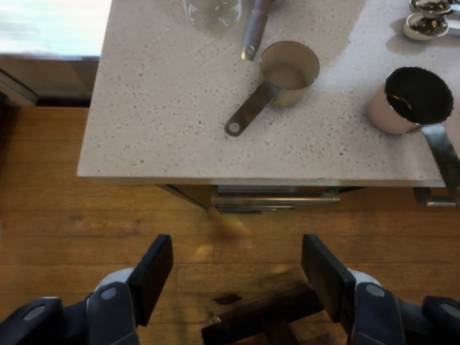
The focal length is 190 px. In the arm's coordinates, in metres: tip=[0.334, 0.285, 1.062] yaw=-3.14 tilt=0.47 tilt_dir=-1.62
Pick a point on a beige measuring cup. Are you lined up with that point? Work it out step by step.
Beige measuring cup: pixel (290, 66)
Spot straight below the gripper: (226, 221)
Error right in the picture ~ 0.062 m
Error up in the picture ~ 0.175 m
Picture right, in the arm's axes = (cos(yaw), sin(yaw)) = (cos(-3.14), sin(-3.14)) = (-1.000, -0.002)
Picture up, in the arm's axes = (-sin(yaw), cos(yaw)) = (0.002, -1.000)
Move = error right * picture right + error up * picture up = 0.062 * (-1.000, -0.002) + 0.175 * (0.002, -1.000) = (-0.062, -0.175) m
New position = tip + move = (0.334, 0.285) + (-0.062, -0.175) = (0.272, 0.110) m
Length of the move = sqrt((-0.062)**2 + (-0.175)**2) = 0.186 m
Lined up (within 0.02 m)? 0.186 >= 0.02, so no
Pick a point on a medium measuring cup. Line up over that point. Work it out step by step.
Medium measuring cup: pixel (422, 98)
Spot straight below the gripper: (226, 221)
Error right in the picture ~ 0.188 m
Error up in the picture ~ 0.131 m
Picture right, in the arm's axes = (cos(yaw), sin(yaw)) = (cos(-3.14), sin(-3.14)) = (-1.000, -0.002)
Picture up, in the arm's axes = (-sin(yaw), cos(yaw)) = (0.002, -1.000)
Move = error right * picture right + error up * picture up = 0.188 * (-1.000, -0.002) + 0.131 * (0.002, -1.000) = (-0.188, -0.131) m
New position = tip + move = (0.334, 0.285) + (-0.188, -0.131) = (0.146, 0.154) m
Length of the move = sqrt((-0.188)**2 + (-0.131)**2) = 0.229 m
Lined up already (within 0.02 m)? 0.229 >= 0.02, so no
